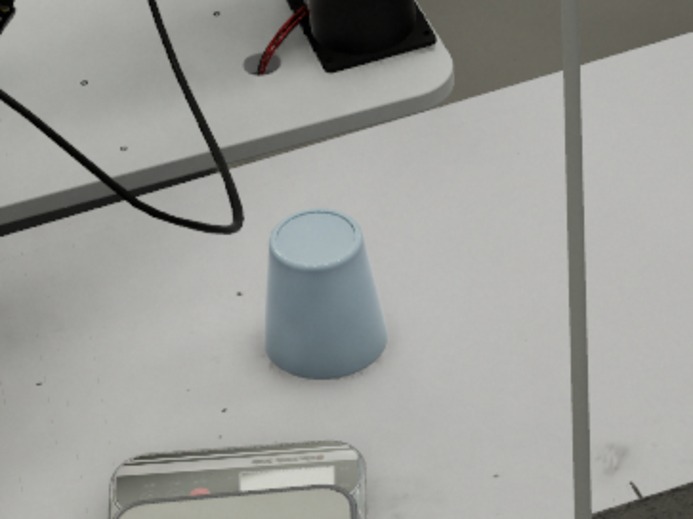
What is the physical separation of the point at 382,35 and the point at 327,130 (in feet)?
0.26

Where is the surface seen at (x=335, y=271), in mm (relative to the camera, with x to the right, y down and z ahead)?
(-7, 7, 1910)

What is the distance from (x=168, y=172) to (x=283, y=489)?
0.37m

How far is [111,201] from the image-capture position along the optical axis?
2.33m

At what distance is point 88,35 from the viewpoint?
224.0cm

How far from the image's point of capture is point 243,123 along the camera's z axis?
7.064 ft

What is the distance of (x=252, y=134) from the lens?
2143 millimetres

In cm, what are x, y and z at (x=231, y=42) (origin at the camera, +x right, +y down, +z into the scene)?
(-7.8, -14.8, 222.2)

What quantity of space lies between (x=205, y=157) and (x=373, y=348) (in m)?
0.24

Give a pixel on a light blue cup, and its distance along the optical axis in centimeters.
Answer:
[319, 317], 192.5 centimeters

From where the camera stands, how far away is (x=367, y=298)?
1936 mm

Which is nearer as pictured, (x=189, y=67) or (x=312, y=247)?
(x=312, y=247)

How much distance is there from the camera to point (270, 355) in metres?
1.97

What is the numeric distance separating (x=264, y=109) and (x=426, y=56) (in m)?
0.12

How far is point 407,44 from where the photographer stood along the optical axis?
219.7 cm

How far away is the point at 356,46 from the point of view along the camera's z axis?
218.9cm

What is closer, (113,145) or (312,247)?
(312,247)
